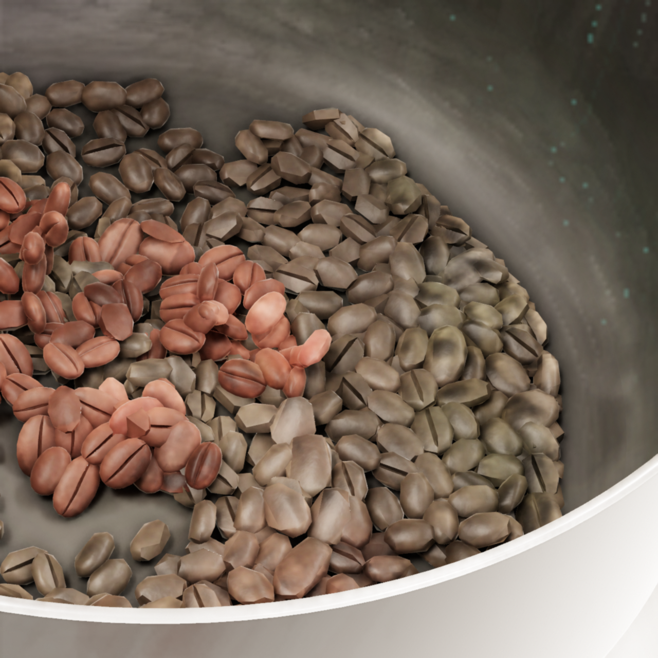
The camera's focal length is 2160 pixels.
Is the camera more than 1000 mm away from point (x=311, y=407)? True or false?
false

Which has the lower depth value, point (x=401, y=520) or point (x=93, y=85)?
point (x=401, y=520)

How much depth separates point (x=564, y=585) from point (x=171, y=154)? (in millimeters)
about 160 mm

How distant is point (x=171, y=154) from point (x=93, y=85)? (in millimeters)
about 27 mm

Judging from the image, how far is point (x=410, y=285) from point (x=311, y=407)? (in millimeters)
about 48 mm

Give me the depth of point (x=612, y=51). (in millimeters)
about 469 mm

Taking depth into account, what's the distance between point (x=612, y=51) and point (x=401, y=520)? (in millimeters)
about 113 mm

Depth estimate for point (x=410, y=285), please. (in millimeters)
about 483 mm

